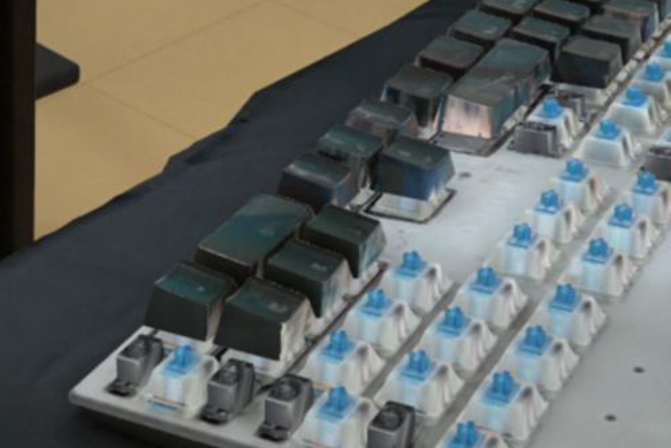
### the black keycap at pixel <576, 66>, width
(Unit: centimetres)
2.1 centimeters

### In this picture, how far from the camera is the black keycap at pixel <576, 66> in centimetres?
44.8 centimeters

